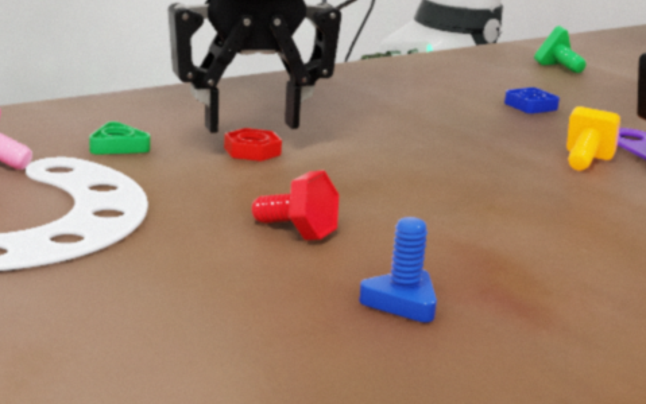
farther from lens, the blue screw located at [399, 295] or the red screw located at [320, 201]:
The red screw
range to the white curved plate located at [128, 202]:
78.2 cm
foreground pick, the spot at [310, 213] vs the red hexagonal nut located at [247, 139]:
The spot at [310, 213]
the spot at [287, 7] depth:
87.1 cm
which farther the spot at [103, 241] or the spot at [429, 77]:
The spot at [429, 77]
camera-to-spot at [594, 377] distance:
59.4 cm
